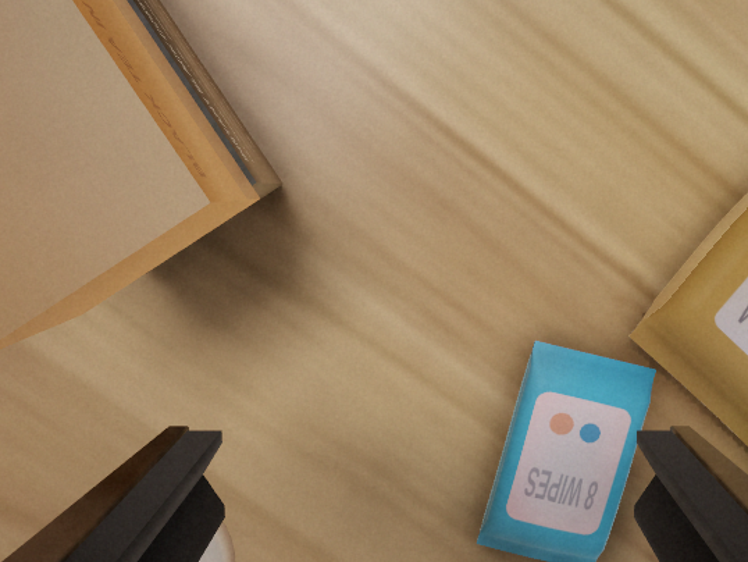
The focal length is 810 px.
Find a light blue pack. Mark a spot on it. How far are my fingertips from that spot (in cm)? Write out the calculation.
Where the fingertips would meet: pixel (429, 446), depth ≈ 19.6 cm
Light blue pack: pixel (567, 436), depth ≈ 33.3 cm
Forward = object depth − fingertip depth = 33.3 − 19.6 = 13.7 cm
Right of the fingertips ≈ 5.6 cm
Down from the fingertips ≈ 2.4 cm
Distance = √(forward² + right² + down²) = √(13.7² + 5.6² + 2.4²) = 15.0 cm
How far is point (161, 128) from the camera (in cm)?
18.5
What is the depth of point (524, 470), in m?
0.333
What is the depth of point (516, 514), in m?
0.335
